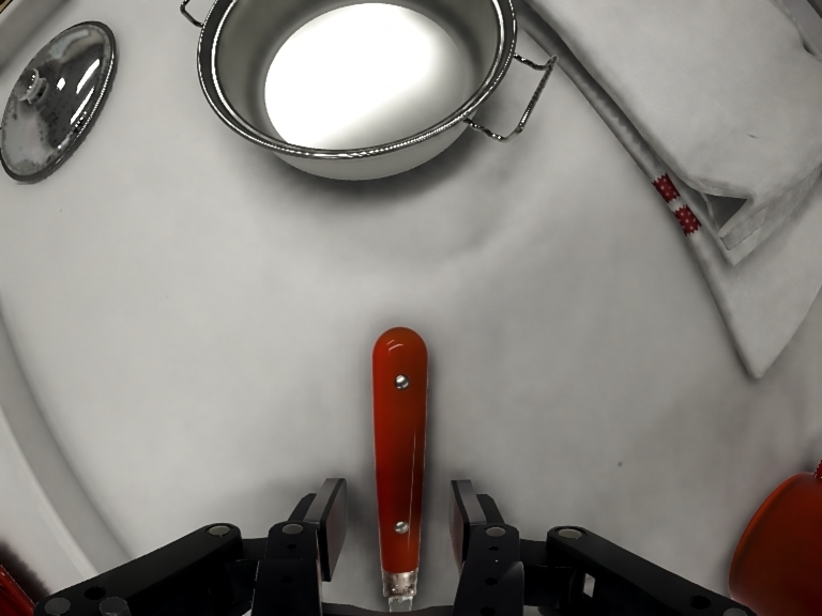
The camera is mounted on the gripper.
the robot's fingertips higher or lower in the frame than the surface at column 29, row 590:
higher
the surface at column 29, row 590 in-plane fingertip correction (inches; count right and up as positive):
-9.4, -4.3
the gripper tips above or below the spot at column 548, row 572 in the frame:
above
